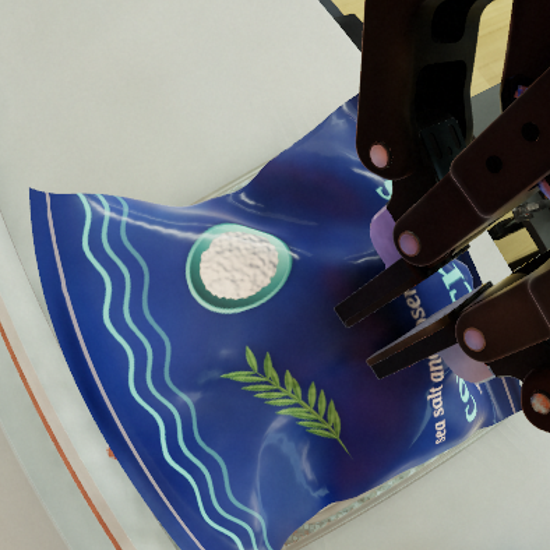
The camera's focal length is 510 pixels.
Between the spot at [476, 486] and the spot at [151, 251], which is further from where the shot was taken?
Answer:
spot at [476, 486]
Between the spot at [272, 547] and the spot at [476, 184], which is further from where the shot was taken?
Answer:
spot at [272, 547]
Between the spot at [515, 540] and the spot at [20, 36], which is further from where the shot was taken?
Answer:
spot at [20, 36]
Now find how far the spot at [272, 547] is from the spot at [494, 277]. Measure in m. Just the number.
Answer:
0.609
How far from the camera would you say the spot at [494, 277] is in m? Just the number.
Answer:
0.657
